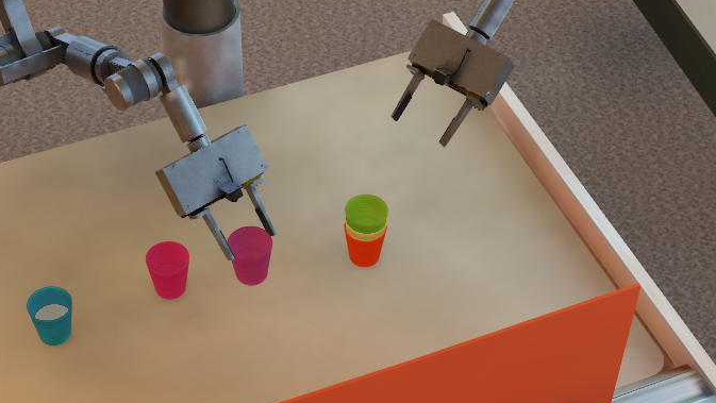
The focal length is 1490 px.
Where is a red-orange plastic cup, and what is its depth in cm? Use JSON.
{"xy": [364, 258], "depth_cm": 263.8}
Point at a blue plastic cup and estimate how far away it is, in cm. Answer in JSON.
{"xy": [50, 299], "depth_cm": 253.7}
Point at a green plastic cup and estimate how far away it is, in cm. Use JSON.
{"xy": [375, 216], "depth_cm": 263.8}
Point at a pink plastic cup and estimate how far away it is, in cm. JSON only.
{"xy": [172, 259], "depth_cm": 261.6}
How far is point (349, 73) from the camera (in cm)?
301.0
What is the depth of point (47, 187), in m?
2.790
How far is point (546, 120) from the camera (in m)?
3.994
